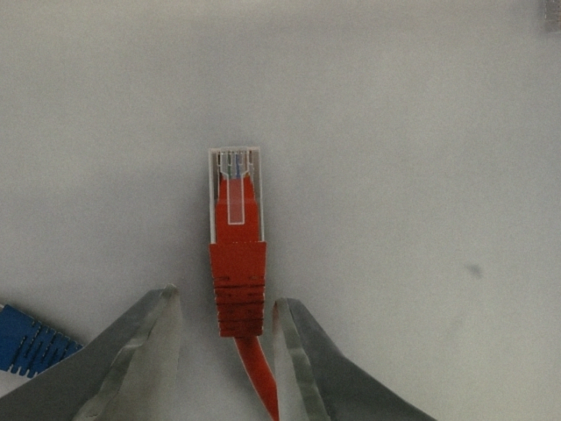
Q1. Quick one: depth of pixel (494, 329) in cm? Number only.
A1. 17.5

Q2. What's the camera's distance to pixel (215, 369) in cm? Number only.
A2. 17.4

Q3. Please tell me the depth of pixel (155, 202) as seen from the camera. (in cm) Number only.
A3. 16.5

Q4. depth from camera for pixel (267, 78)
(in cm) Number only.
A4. 16.1

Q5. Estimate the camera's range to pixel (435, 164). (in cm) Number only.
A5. 16.6

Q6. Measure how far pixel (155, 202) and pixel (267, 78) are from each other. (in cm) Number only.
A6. 4.0

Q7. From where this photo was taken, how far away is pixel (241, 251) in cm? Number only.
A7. 15.4

